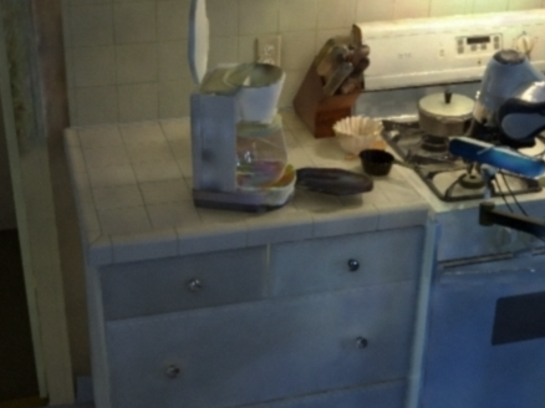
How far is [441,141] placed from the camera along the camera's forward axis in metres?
2.565

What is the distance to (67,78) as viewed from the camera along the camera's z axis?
2.498m

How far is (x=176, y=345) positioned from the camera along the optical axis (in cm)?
223.0

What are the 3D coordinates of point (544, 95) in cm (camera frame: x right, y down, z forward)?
(59.3, -23.8, 209.5)

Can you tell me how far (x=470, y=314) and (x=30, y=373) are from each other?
4.884ft

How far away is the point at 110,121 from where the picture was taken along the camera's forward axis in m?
2.586

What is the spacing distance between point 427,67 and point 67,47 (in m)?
0.962

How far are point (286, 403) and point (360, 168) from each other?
0.618m

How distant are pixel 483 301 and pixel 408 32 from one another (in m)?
0.758

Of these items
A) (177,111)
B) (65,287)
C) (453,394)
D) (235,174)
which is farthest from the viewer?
(65,287)

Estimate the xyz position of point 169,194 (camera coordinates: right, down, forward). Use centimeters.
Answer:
(-24.0, -2.2, 224.9)

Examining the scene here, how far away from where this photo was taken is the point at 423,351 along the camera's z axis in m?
2.378

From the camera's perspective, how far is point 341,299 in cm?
230.0

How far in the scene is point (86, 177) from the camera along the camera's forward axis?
231.6cm

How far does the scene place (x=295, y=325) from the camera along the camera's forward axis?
2299mm

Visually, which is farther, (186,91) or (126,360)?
(186,91)

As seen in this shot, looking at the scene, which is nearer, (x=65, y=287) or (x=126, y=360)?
(x=126, y=360)
